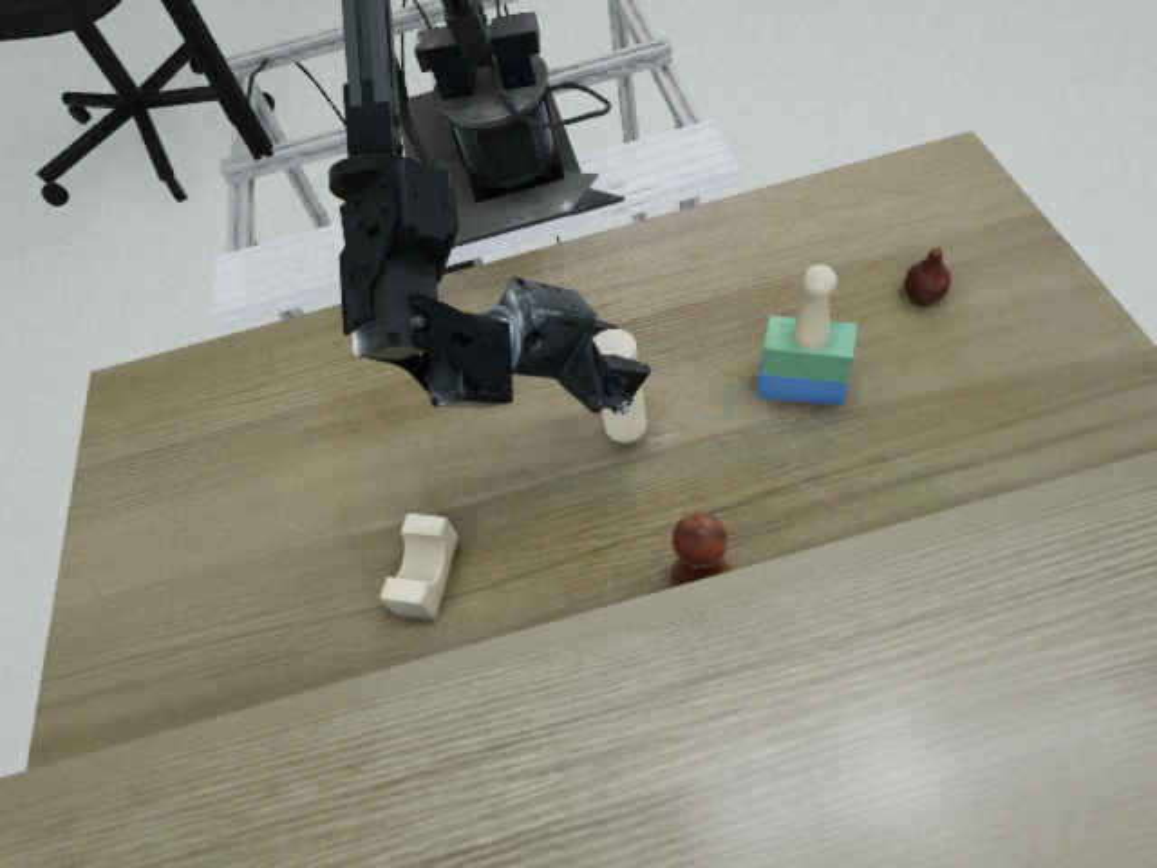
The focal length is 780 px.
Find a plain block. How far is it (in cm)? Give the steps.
Position in the image: (425, 594)
Opposite edges: (405, 616), (434, 515)
Apparent span = √((434 - 405)² + (616 - 515)²) = 105 px
Actual span ≈ 6.7 cm
Depth = focal length · actual span / apparent span = 780 · 6.7 / 105 = 49.8 cm
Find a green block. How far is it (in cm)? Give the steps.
Position in the image: (781, 355)
Opposite edges: (762, 343), (853, 353)
Apparent span = √((853 - 762)² + (353 - 343)²) = 92 px
Actual span ≈ 5.8 cm
Depth = focal length · actual span / apparent span = 780 · 5.8 / 92 = 49.2 cm
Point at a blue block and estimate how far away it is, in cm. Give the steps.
Position in the image: (834, 393)
Opposite edges: (757, 380), (843, 400)
Apparent span = √((843 - 757)² + (400 - 380)²) = 88 px
Actual span ≈ 6.1 cm
Depth = focal length · actual span / apparent span = 780 · 6.1 / 88 = 54.1 cm
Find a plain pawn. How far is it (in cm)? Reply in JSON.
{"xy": [812, 319], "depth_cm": 49.6}
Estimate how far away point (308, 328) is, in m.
0.676
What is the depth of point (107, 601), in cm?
55.8
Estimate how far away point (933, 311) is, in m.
0.588
